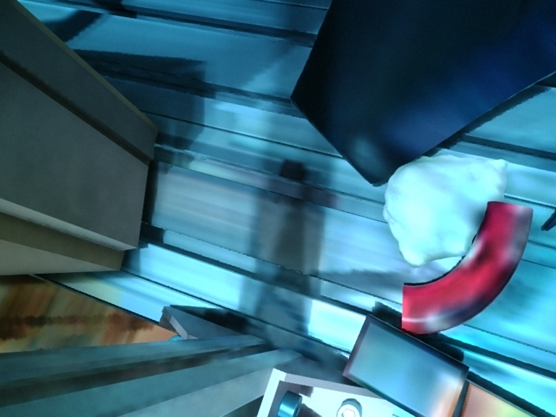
Query: what is distance of the crumpled tissue to the camera
Tell me briefly.
Result: Maybe 161 mm.
Query: Quick one: depth of the cardboard box at pixel (21, 245)? Answer in a sentence.
Result: It's about 146 mm away.
Query: Looking at the crumpled tissue, how wide is it? Tell me briefly.
Result: The crumpled tissue: about 44 mm.
